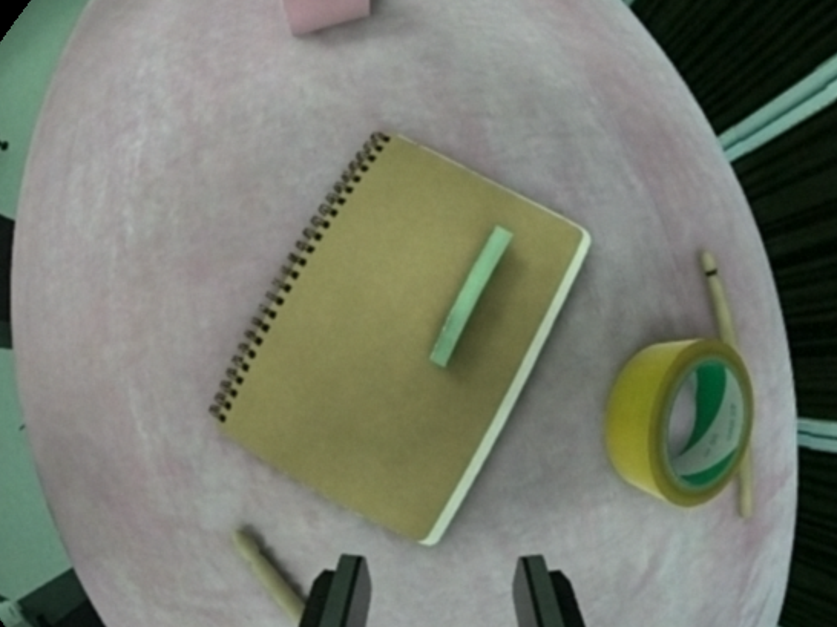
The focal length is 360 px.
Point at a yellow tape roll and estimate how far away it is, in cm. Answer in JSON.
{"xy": [633, 391], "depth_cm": 19.3}
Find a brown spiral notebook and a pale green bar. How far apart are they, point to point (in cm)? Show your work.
Brown spiral notebook: at (376, 442), depth ≈ 18.8 cm
Pale green bar: at (465, 308), depth ≈ 17.7 cm
Difference in the image plane ≈ 8.5 cm
Depth difference = 18.8 − 17.7 = 1.1 cm
Straight-line distance = √(difference in the image plane² + depth difference²) = √(8.5² + 1.1²) = 8.6 cm
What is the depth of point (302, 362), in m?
0.19
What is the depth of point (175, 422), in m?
0.18
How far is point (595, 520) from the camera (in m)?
0.21
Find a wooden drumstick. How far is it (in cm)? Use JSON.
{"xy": [250, 551], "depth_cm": 17.0}
